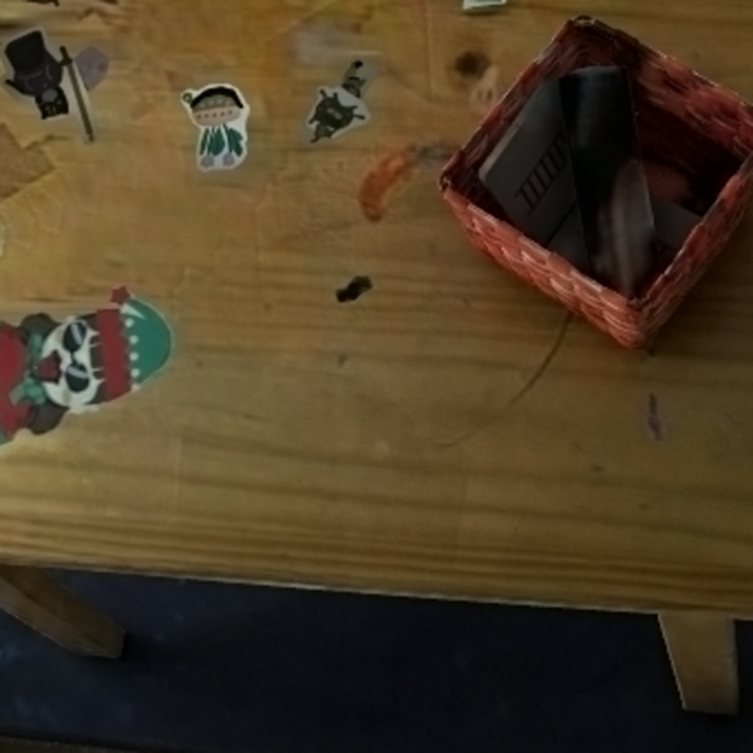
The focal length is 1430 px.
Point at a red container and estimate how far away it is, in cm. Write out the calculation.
Position in the image: (714, 140)
Endpoints: (532, 284), (680, 61)
Apparent size = √((680 - 532)² + (284 - 61)²) = 268 px
True size ≈ 14.0 cm
Depth = focal length × true size / apparent size = 1430 × 14.0 / 268 = 74.7 cm
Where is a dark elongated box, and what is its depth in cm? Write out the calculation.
Position in the image: (603, 107)
Endpoints: (574, 190), (644, 178)
Apparent size = √((644 - 574)² + (190 - 178)²) = 71 px
True size ≈ 3.8 cm
Depth = focal length × true size / apparent size = 1430 × 3.8 / 71 = 76.5 cm
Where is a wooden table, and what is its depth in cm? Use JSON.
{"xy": [237, 182], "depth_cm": 84.9}
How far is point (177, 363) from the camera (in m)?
0.800
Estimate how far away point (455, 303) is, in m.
0.794
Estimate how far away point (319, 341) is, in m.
0.795
